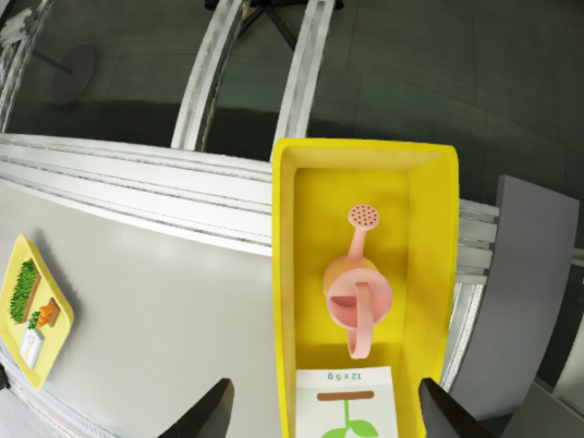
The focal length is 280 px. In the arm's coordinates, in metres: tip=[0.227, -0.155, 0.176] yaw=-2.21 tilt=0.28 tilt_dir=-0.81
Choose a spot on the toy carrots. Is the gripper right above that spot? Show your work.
Toy carrots: at (50, 318)
Where the gripper would land: (317, 293)
Offset right in the picture ≈ -0.381 m
Offset up in the picture ≈ -0.075 m
Picture right, in the arm's axes = (cos(yaw), sin(yaw)) = (cos(-2.21), sin(-2.21)) = (-0.597, -0.803)
Picture up, in the arm's axes = (-sin(yaw), cos(yaw)) = (0.803, -0.597)
Move = offset right × picture right + offset up × picture up = -0.381 × (-0.597, -0.803) + (-0.075) × (0.803, -0.597) = (0.167, 0.351) m
New position = tip + move = (0.227, -0.155) + (0.167, 0.351) = (0.394, 0.196) m
Distance to move = √(0.167² + 0.351²) = 0.389 m
Lined up (within 0.02 m)? 0.389 ≥ 0.02, so no
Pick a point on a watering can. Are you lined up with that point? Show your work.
Watering can: at (362, 284)
Where the gripper would land: (317, 293)
Offset right in the picture ≈ 0.031 m
Offset up in the picture ≈ 0.025 m
Picture right, in the arm's axes = (cos(yaw), sin(yaw)) = (cos(-2.21), sin(-2.21)) = (-0.597, -0.803)
Picture up, in the arm's axes = (-sin(yaw), cos(yaw)) = (0.803, -0.597)
Move = offset right × picture right + offset up × picture up = 0.031 × (-0.597, -0.803) + 0.025 × (0.803, -0.597) = (0.002, -0.040) m
New position = tip + move = (0.227, -0.155) + (0.002, -0.040) = (0.229, -0.195) m
Distance to move = √(0.002² + (-0.040)²) = 0.040 m
Lined up (within 0.02 m)? 0.040 ≥ 0.02, so no
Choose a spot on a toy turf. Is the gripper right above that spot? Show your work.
Toy turf: at (26, 275)
Where the gripper would land: (317, 293)
Offset right in the picture ≈ -0.401 m
Offset up in the picture ≈ -0.010 m, after correcting for the viewing angle (in raw pixels, the point is above the landing spot)
Picture right, in the arm's axes = (cos(yaw), sin(yaw)) = (cos(-2.21), sin(-2.21)) = (-0.597, -0.803)
Picture up, in the arm's axes = (-sin(yaw), cos(yaw)) = (0.803, -0.597)
Move = offset right × picture right + offset up × picture up = -0.401 × (-0.597, -0.803) + (-0.010) × (0.803, -0.597) = (0.231, 0.328) m
New position = tip + move = (0.227, -0.155) + (0.231, 0.328) = (0.458, 0.173) m
Distance to move = √(0.231² + 0.328²) = 0.401 m
Lined up (within 0.02 m)? 0.401 ≥ 0.02, so no
